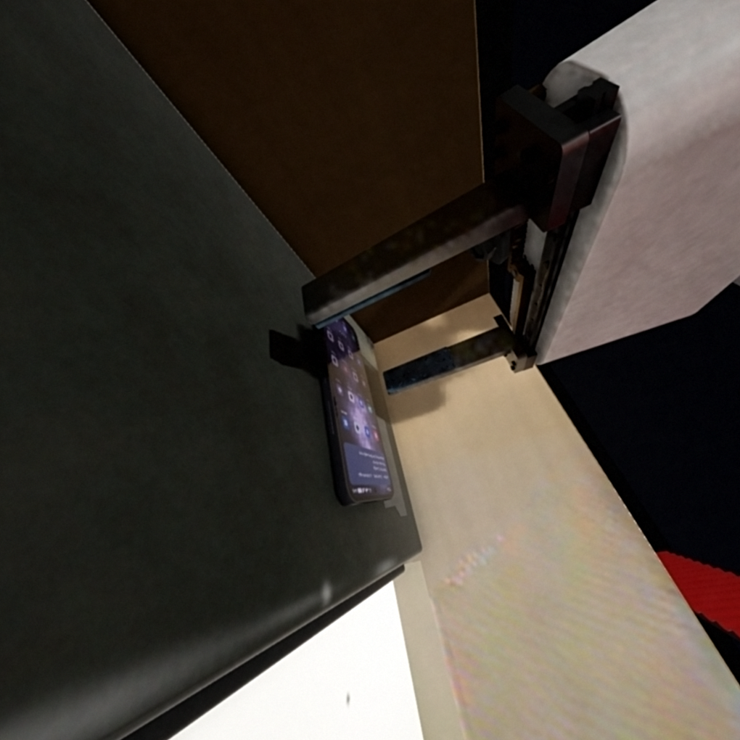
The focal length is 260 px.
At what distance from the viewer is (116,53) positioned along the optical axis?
116 mm

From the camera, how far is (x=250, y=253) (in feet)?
0.51

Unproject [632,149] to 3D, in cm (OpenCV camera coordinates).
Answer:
(6.6, -5.6, 6.6)

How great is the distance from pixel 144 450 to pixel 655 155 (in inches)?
6.07

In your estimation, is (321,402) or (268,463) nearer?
(268,463)

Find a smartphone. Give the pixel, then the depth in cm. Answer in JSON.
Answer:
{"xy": [331, 342], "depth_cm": 20.0}

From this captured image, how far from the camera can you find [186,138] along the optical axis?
0.14 meters

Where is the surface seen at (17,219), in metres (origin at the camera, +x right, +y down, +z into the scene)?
(-0.086, -0.037, 0.063)

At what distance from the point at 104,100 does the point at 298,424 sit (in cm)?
15.1

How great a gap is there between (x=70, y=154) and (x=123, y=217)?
19mm

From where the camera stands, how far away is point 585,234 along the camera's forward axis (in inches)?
3.53

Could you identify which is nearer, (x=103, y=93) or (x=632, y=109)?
(x=632, y=109)

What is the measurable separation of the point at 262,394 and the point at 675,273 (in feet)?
0.63

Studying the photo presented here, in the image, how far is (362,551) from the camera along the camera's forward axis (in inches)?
5.70

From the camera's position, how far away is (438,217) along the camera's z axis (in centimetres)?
9.8

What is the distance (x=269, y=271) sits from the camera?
16.9 cm

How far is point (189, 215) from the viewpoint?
0.392 ft

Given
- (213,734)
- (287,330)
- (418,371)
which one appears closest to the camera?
(213,734)
